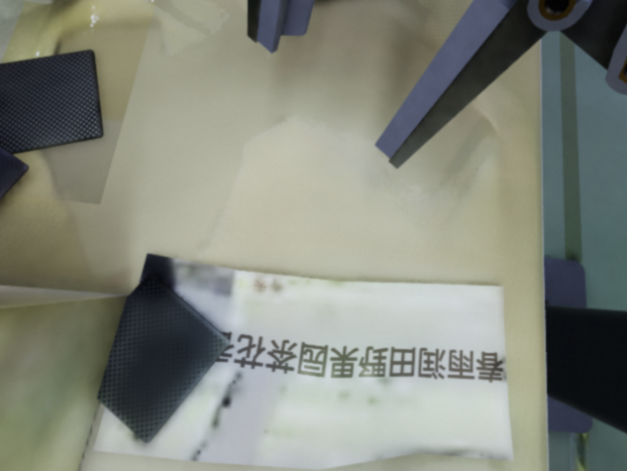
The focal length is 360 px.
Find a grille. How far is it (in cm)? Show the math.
Position in the image: (170, 333)
Opposite edges: (116, 332), (190, 392)
Apparent size = √((190 - 116)² + (392 - 332)²) = 95 px
Physical size ≈ 4.5 cm
Depth = focal length × physical size / apparent size = 360 × 4.5 / 95 = 17.1 cm
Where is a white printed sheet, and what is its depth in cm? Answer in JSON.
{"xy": [405, 377], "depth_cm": 17.7}
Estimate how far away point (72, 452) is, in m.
0.152
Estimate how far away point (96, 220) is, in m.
0.185
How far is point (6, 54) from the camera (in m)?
0.203
